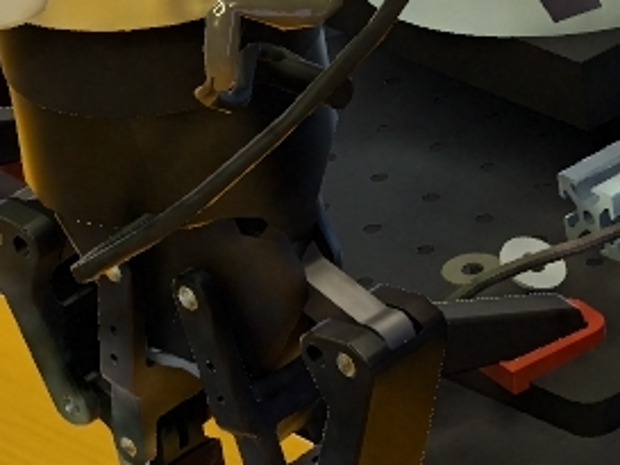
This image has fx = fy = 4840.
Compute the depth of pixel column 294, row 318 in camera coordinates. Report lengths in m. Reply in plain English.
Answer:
About 1.125 m from the camera.
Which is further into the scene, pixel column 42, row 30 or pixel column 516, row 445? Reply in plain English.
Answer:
That would be pixel column 516, row 445.
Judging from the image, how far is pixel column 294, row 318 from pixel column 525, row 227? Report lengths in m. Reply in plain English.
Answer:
About 0.402 m.
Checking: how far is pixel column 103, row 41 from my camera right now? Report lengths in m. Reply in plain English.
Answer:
About 1.083 m.
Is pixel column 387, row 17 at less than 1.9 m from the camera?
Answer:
yes
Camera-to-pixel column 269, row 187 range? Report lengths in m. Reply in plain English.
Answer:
1.109 m or so.
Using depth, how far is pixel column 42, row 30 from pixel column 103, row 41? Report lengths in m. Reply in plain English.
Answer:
About 0.016 m, straight-line.
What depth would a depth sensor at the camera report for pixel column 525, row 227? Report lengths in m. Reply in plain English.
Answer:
Maybe 1.520 m.
